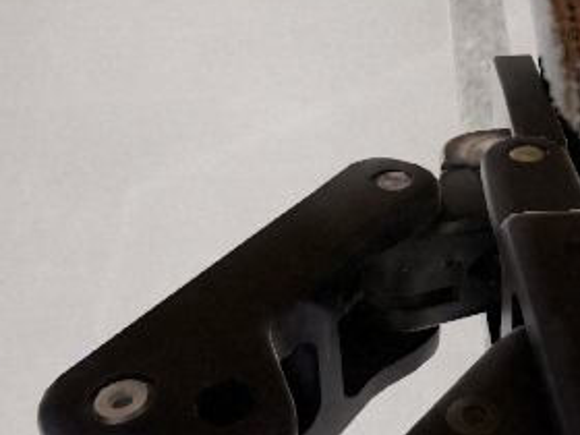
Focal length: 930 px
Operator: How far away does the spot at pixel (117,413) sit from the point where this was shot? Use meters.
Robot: I'd say 0.086 meters.
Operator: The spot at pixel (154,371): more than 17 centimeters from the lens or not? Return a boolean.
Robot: False
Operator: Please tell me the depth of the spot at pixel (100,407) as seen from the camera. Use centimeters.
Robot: Close to 8.7 centimeters.
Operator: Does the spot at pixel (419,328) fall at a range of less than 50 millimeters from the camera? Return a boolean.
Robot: False
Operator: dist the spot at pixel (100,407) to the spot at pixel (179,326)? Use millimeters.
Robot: approx 12 millimeters
